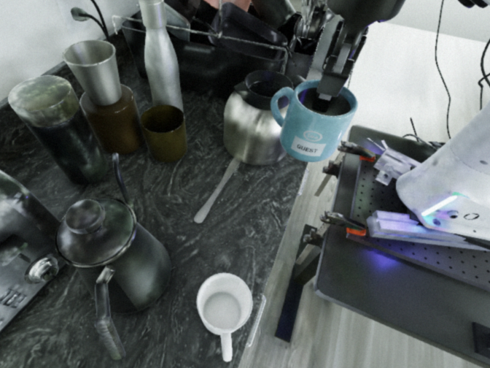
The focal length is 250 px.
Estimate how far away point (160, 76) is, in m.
0.504
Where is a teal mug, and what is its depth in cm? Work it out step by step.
Location: (316, 127)
Edges: (307, 81), (328, 156)
Span in the image = √((328 − 307)² + (156 − 81)²) = 78 px
True span ≈ 10.7 cm
Distance from the camera = focal length × true span ÷ span in the image = 250 × 10.7 ÷ 78 = 34.3 cm
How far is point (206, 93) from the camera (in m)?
0.708
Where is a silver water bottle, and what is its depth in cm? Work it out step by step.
Location: (160, 47)
Edges: (146, 72), (178, 68)
Span in the image = √((178 − 146)² + (72 − 68)²) = 32 px
True span ≈ 6.5 cm
Distance from the camera = focal length × true span ÷ span in the image = 250 × 6.5 ÷ 32 = 50.8 cm
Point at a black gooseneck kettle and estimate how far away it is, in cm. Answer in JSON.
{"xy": [133, 281], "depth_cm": 33.6}
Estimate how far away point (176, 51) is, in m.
0.629
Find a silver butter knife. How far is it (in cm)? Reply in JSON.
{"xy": [230, 169], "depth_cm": 55.9}
